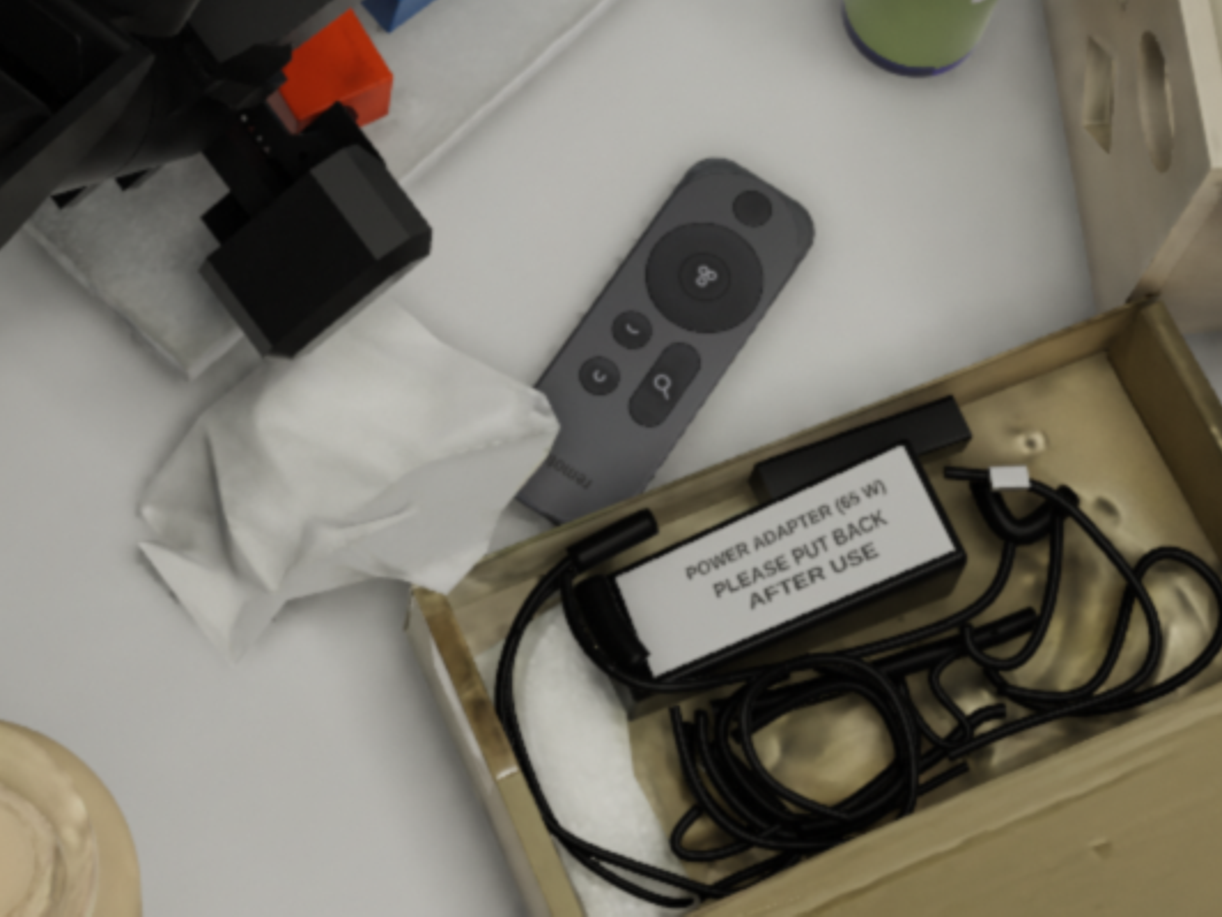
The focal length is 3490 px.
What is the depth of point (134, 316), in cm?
111.7
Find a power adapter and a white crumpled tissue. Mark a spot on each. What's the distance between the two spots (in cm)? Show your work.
Power adapter: at (738, 605), depth: about 108.0 cm
White crumpled tissue: at (403, 440), depth: about 111.6 cm
Difference across the image: about 11.7 cm
Depth difference = 111.6 - 108.0 = 3.6 cm
Distance = sqrt(difference across the image^2 + depth difference^2) = sqrt(11.7^2 + 3.6^2) = 12.2 cm
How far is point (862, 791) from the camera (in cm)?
108.5
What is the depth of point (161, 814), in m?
1.067
